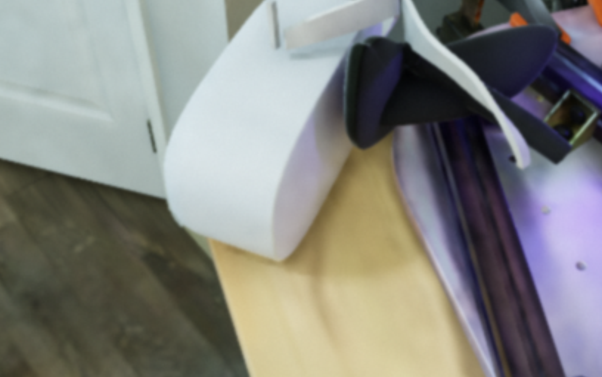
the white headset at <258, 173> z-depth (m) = 0.391
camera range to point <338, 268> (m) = 0.447
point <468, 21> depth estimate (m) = 0.625
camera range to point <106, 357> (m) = 1.587
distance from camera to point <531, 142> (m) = 0.438
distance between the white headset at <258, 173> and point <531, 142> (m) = 0.154
